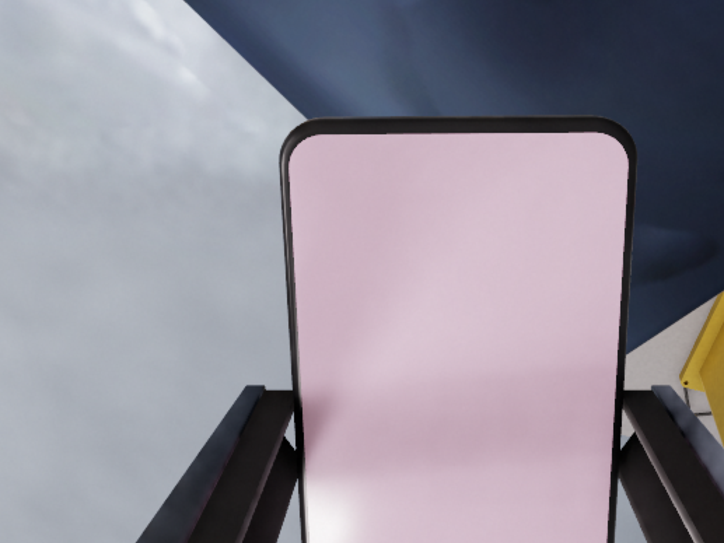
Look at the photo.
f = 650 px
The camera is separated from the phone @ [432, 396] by 14.8 cm.
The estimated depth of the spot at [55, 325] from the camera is 119.5 cm.
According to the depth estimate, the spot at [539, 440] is 14.8 cm from the camera.
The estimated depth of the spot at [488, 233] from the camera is 13.4 cm.
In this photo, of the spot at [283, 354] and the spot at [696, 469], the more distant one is the spot at [283, 354].
